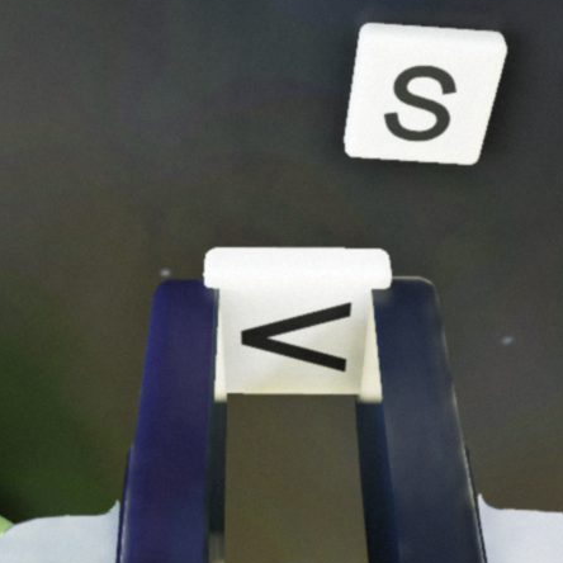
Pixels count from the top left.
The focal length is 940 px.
**Camera distance of the spot at pixel (332, 364)? Reply in plain English.**
The depth of the spot at pixel (332, 364) is 0.101 m.

**I'd like the distance from the camera to the spot at pixel (562, 279). Reply in plain English.**
Seen from the camera, the spot at pixel (562, 279) lies at a depth of 0.151 m.

**What distance is the spot at pixel (414, 327) from the camera at? Reply in plain English.**
The spot at pixel (414, 327) has a depth from the camera of 0.089 m.

**The spot at pixel (291, 398) farther than the spot at pixel (166, 66) by? Reply in plain English.**
From the viewpoint, the spot at pixel (291, 398) is farther than the spot at pixel (166, 66) by approximately 0.045 m.

**Could you estimate how far the spot at pixel (122, 9) is from the camera? Reply in plain English.**
Seen from the camera, the spot at pixel (122, 9) lies at a depth of 0.121 m.

**distance camera the spot at pixel (208, 67)
Reply in plain English.**
The distance between the lens and the spot at pixel (208, 67) is 0.126 m.

